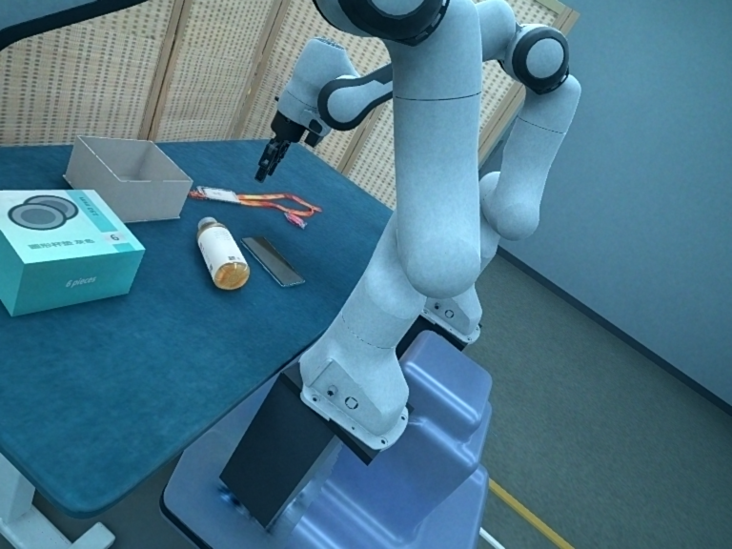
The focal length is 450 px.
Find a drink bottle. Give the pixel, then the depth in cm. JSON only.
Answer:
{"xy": [230, 257], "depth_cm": 85.1}

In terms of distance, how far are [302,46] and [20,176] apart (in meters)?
1.301

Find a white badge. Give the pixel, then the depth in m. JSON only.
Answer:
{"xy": [205, 193], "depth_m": 1.119}

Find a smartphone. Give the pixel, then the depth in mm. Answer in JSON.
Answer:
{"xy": [254, 246], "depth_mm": 1028}

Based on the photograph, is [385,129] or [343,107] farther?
[385,129]

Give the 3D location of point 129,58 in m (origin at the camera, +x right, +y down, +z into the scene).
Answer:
(-0.714, -0.651, 1.352)

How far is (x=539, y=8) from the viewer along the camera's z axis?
1.575 m

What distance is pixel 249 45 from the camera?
178.4 cm

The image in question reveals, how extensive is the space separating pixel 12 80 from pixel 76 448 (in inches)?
41.92

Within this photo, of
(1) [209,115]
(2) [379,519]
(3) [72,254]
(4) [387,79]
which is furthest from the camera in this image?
(1) [209,115]

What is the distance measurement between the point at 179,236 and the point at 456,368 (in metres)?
0.660

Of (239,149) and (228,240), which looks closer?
(228,240)

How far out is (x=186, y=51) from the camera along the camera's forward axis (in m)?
1.501

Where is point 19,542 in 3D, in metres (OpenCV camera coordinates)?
(-0.760, 0.589, 0.984)

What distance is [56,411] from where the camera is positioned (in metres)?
0.544

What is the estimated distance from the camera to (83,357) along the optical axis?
61.6cm

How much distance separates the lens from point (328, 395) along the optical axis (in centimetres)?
73.0

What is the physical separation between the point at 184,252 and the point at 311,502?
2.025ft

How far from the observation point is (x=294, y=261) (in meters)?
1.080

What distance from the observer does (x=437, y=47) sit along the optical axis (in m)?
0.490
